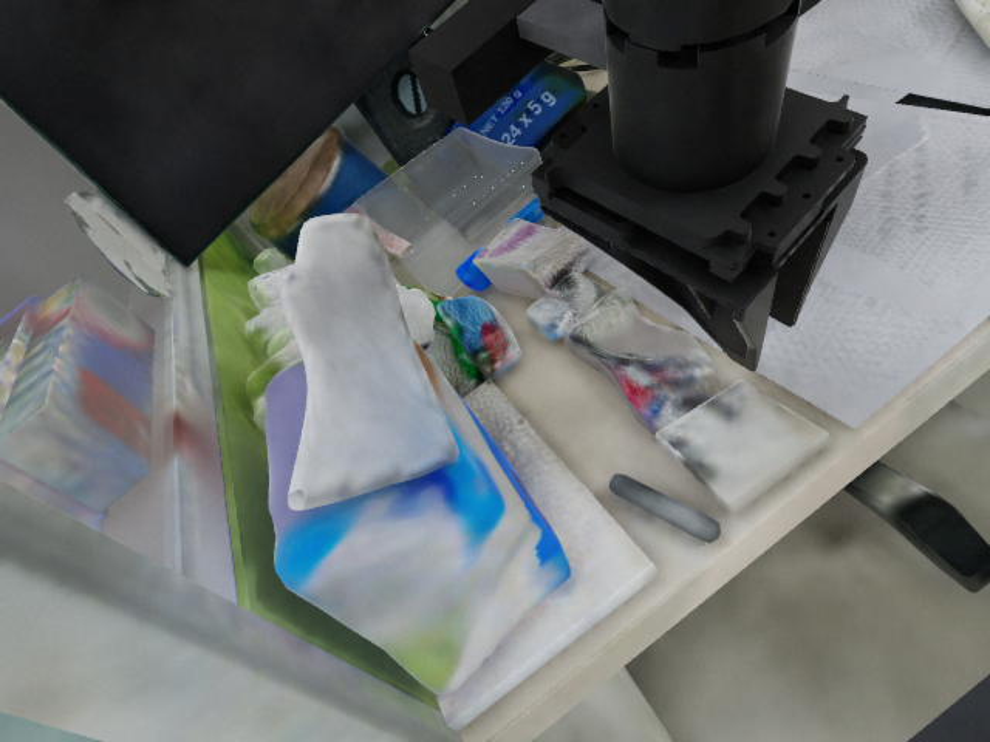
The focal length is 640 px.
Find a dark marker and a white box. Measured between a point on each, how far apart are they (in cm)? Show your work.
Dark marker: at (641, 498), depth ≈ 32.5 cm
White box: at (764, 447), depth ≈ 30.9 cm
Difference in the image plane ≈ 6.2 cm
Depth difference = 32.5 - 30.9 = 1.6 cm
Straight-line distance = sqrt(difference in the image plane^2 + depth difference^2) = sqrt(6.2^2 + 1.6^2) = 6.4 cm
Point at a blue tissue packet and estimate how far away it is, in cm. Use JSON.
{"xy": [406, 535], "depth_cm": 23.8}
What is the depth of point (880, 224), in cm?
36.9
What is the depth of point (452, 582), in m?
0.259
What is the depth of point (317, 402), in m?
0.214
